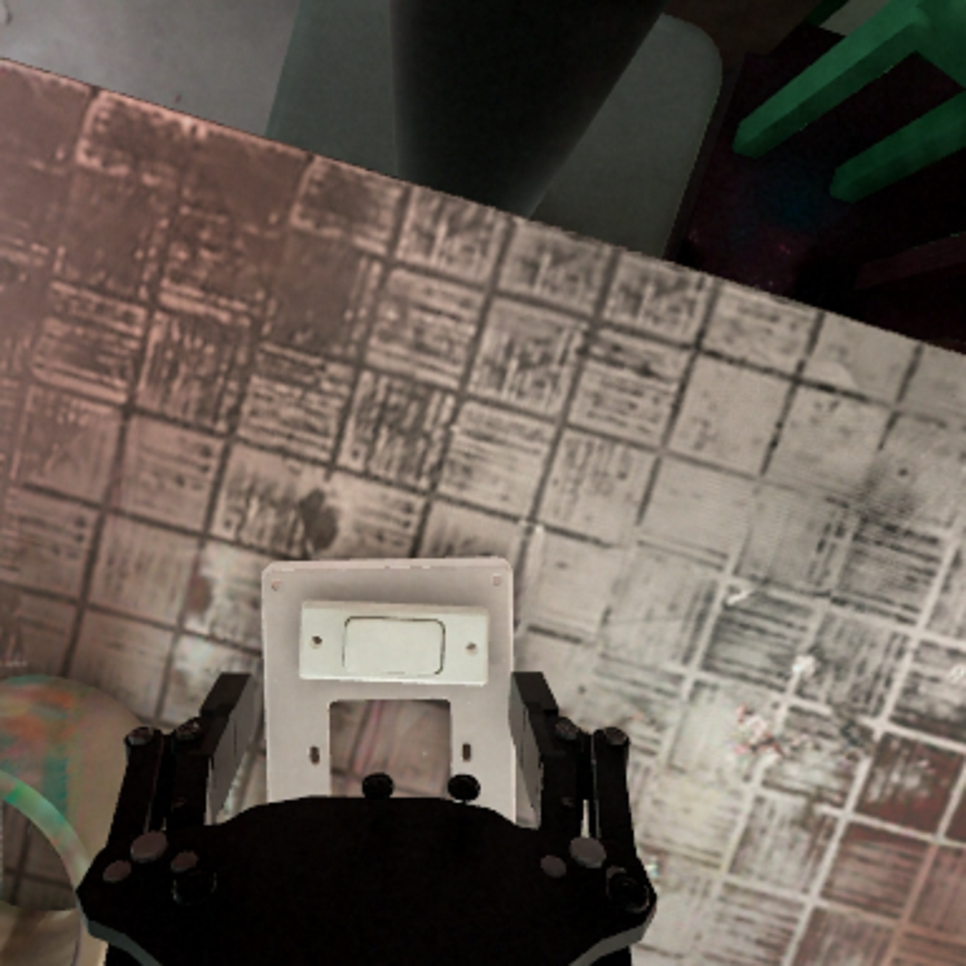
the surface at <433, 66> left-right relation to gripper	right
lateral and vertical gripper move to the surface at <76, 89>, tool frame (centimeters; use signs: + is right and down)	-9.2, -16.8
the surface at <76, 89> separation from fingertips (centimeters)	20.0
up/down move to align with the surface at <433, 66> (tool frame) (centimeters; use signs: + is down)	-21.4
